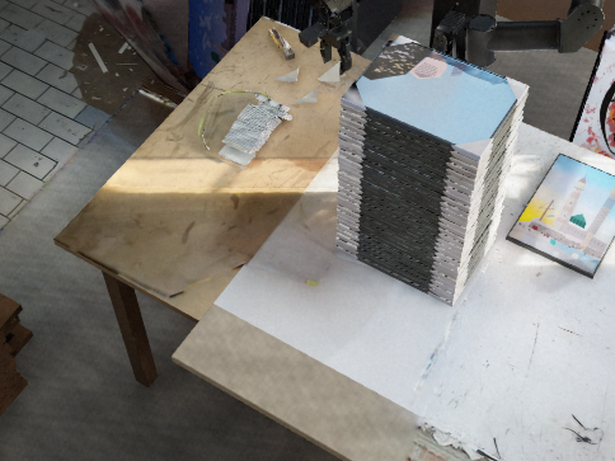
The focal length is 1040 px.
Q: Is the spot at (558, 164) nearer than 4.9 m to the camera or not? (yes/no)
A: Yes.
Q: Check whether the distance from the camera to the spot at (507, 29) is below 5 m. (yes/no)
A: Yes.
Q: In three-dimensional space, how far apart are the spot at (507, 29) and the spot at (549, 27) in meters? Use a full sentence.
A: The 3D distance between the spot at (507, 29) and the spot at (549, 27) comes to 0.10 m.
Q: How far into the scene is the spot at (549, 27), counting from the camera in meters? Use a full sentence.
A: The distance between the lens and the spot at (549, 27) is 2.63 m.
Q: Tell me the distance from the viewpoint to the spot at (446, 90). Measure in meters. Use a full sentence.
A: Along the camera's viewing axis, the spot at (446, 90) is 2.37 m out.
